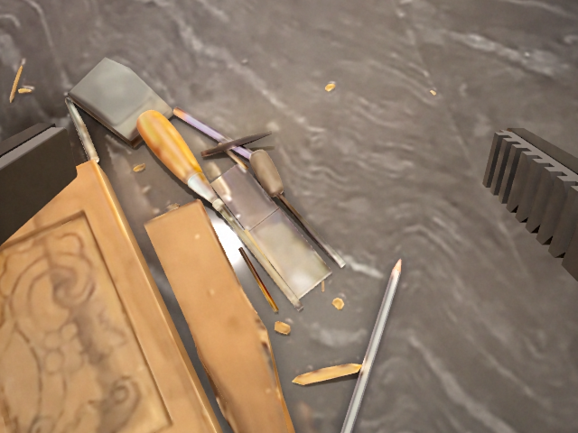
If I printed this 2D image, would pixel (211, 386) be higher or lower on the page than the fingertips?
lower
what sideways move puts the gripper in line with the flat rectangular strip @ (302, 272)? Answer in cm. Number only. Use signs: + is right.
+1.4
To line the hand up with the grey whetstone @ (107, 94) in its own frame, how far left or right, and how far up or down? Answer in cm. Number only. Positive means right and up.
-19.1, -6.8
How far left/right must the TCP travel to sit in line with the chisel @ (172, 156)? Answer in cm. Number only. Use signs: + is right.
-11.0
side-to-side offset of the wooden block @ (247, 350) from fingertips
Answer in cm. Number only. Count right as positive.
-3.1
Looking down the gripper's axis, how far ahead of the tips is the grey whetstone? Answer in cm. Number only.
37.4
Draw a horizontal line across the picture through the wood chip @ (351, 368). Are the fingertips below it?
no
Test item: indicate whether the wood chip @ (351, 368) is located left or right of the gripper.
right
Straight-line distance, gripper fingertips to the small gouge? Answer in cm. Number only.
31.6
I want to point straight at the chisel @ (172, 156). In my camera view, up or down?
down
